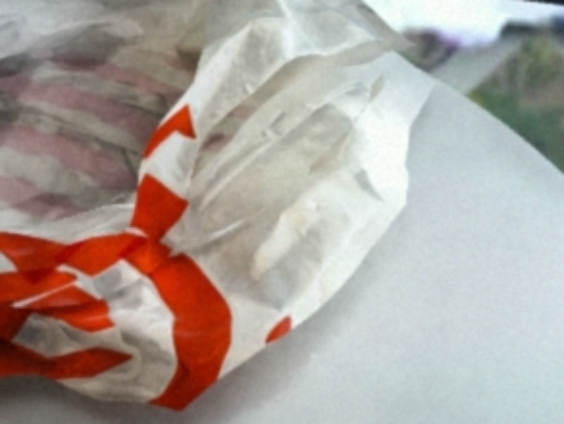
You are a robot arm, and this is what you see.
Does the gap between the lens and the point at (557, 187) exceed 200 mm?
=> yes
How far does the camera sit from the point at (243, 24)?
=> The range from the camera to the point at (243, 24) is 311 mm.
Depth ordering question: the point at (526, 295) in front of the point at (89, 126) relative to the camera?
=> yes
